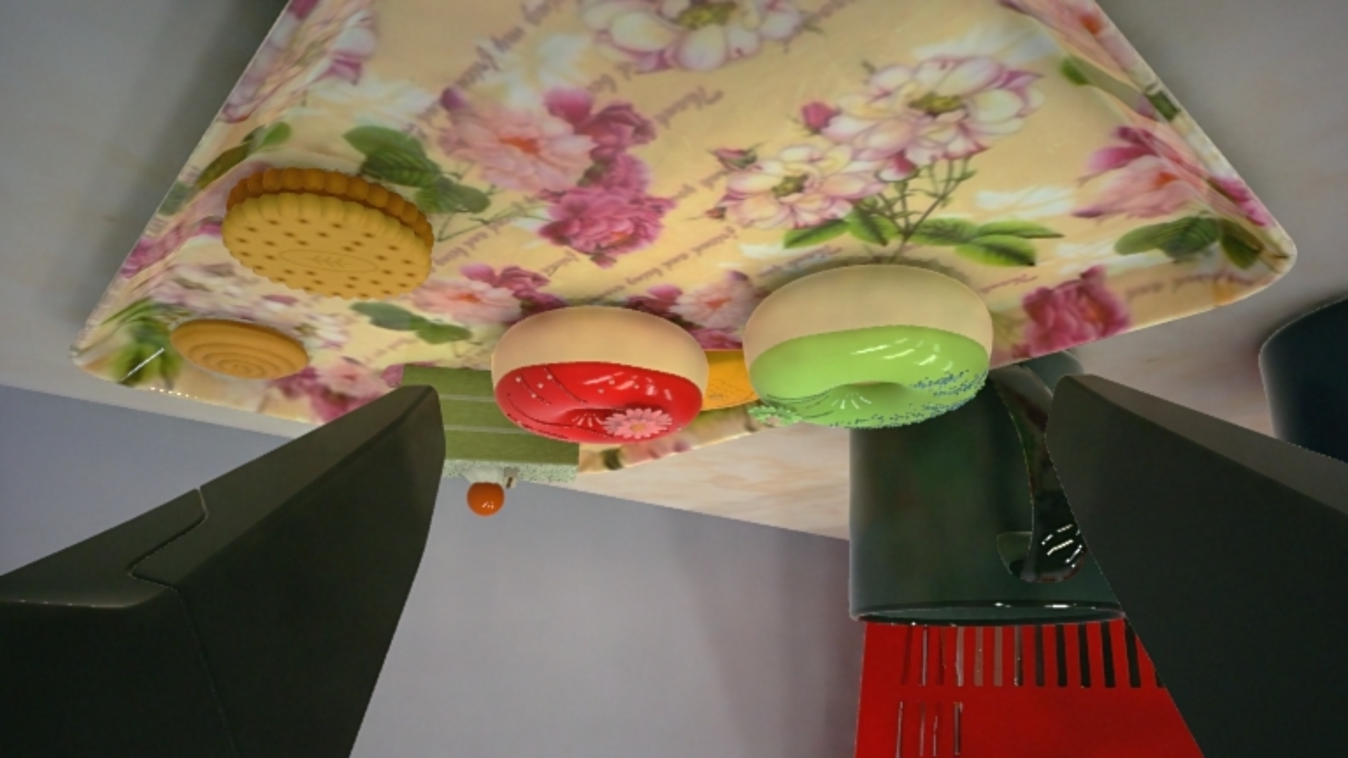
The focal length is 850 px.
In this picture, how far from the camera is the round cookie @ (301,248) in centimeters?
19.9 cm

Tell me if the green donut @ (890,330) would slide into a 11 cm opening without touching the sides. (yes/no)
Yes

Would the red donut @ (601,355) go between two walls 15 cm apart? (yes/no)
Yes

Camera distance of the red donut @ (601,355) in centimeters?
24.2 cm

